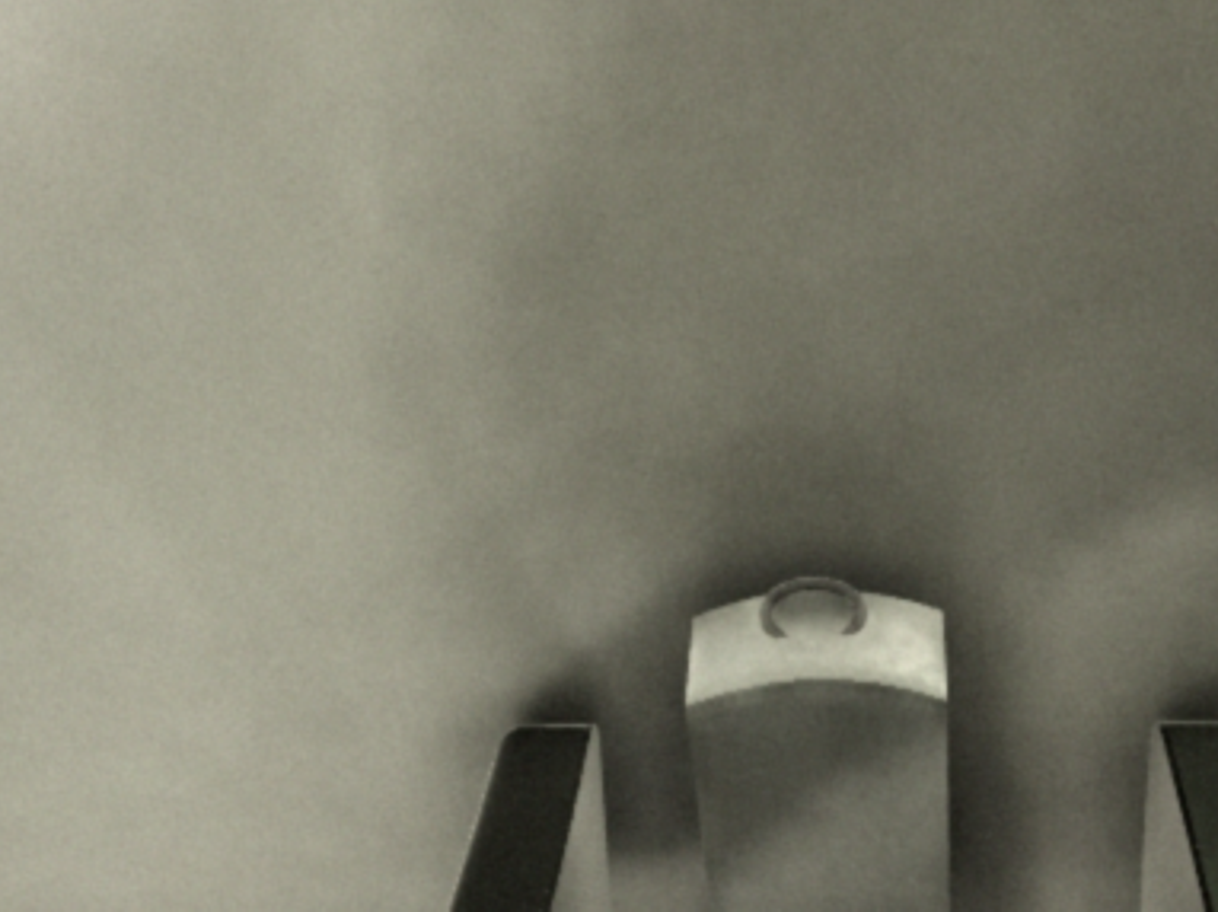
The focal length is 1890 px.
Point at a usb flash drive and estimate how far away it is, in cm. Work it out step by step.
Pixel: (814, 821)
Endpoints: (689, 747), (946, 743)
Size in the image = sqrt((946 - 689)^2 + (747 - 743)^2) = 257 px
Physical size ≈ 1.7 cm
Depth = focal length * physical size / size in the image = 1890 * 1.7 / 257 = 12.5 cm
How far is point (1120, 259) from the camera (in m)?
0.114
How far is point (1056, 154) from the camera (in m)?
0.109
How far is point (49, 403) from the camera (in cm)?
12.0
